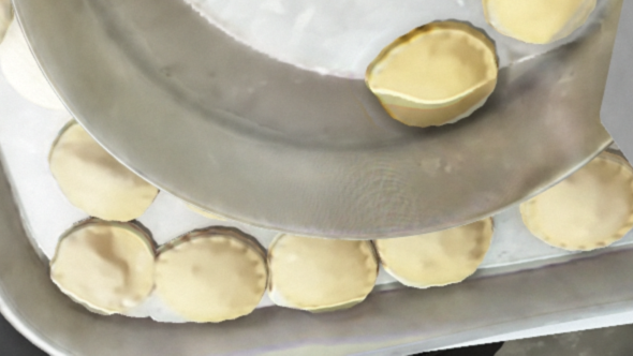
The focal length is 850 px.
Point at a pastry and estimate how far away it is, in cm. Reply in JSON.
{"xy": [193, 293], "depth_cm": 42.0}
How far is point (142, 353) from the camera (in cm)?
43.6
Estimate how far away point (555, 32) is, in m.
0.35
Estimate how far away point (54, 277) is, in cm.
42.2
